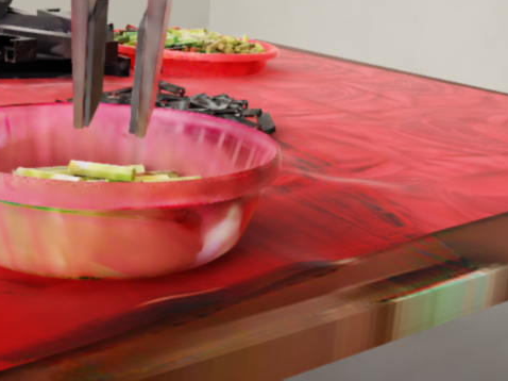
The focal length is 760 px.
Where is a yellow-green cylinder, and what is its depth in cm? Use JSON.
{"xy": [125, 175], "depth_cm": 41.5}
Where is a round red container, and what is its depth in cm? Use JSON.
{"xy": [216, 62], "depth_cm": 92.3}
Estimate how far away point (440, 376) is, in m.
1.331
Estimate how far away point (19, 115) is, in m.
0.434
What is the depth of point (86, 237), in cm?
30.9
